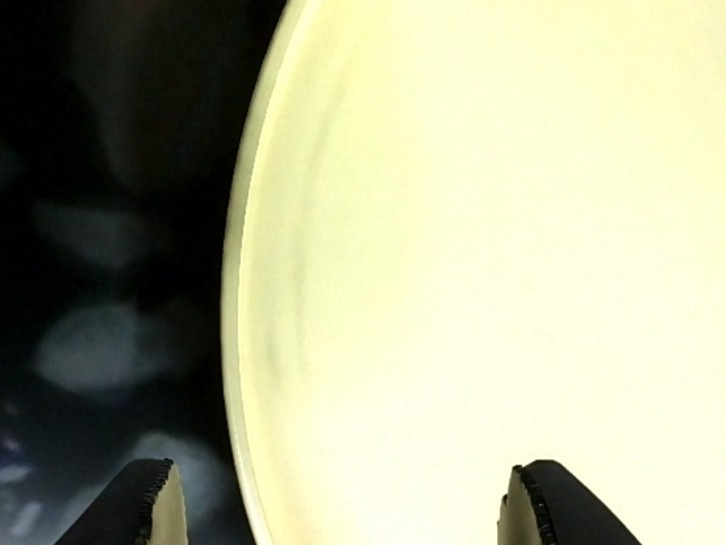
<question>Point (187, 469) vs point (296, 25): is the first one farther from the camera?</question>
<answer>Yes.</answer>
<question>Estimate the camera's range to point (534, 427). Tell me briefly.</question>
<answer>0.176 metres or so.</answer>
<question>distance camera point (282, 4)
Tell me briefly.</question>
<answer>Somewhere near 0.157 metres.</answer>
<question>What depth would a depth sensor at the camera report for point (471, 48)? Tell me briefly.</question>
<answer>The camera is 0.165 metres from point (471, 48).</answer>
<question>What's the depth of point (167, 454) in this frame? Tell me briefly.</question>
<answer>0.159 metres.</answer>
<question>Checking: how far is point (282, 4) from point (471, 48)? Tell me briefly.</question>
<answer>Looks like 0.028 metres.</answer>
